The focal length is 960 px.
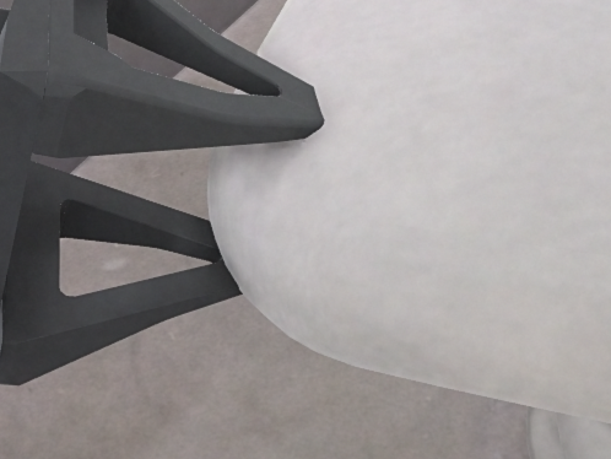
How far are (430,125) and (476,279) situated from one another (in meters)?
0.037

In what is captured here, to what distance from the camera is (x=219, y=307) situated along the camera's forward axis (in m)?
1.357

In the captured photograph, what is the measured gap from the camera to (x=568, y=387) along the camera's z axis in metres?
0.220

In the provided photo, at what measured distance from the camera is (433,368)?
23.3 cm

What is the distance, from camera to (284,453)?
1.195 m

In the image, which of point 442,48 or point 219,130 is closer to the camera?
point 219,130

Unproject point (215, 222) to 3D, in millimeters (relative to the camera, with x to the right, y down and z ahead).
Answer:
(-24, -2, 259)

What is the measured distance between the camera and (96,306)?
0.791 ft

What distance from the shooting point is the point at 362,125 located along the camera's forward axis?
9.03 inches

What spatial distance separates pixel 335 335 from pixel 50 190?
0.299 feet

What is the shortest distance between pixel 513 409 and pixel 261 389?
311 mm

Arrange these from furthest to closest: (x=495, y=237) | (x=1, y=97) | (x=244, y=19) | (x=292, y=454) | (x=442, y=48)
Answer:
(x=244, y=19), (x=292, y=454), (x=442, y=48), (x=495, y=237), (x=1, y=97)

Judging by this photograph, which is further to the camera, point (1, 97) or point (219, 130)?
point (219, 130)

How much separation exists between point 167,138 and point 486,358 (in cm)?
8.7

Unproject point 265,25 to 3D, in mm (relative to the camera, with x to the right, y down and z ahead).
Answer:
(-76, -393, 1828)

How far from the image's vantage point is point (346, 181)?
22.4 cm

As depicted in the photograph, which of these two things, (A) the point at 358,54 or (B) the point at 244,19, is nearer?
(A) the point at 358,54

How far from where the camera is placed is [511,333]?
0.216 meters

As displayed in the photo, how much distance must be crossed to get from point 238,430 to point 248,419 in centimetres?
1.9

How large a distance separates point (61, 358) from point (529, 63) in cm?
13.6

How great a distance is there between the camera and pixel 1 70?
0.582 feet

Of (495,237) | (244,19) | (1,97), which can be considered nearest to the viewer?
(1,97)

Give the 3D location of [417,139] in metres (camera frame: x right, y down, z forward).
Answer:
(0.026, -0.021, 0.222)
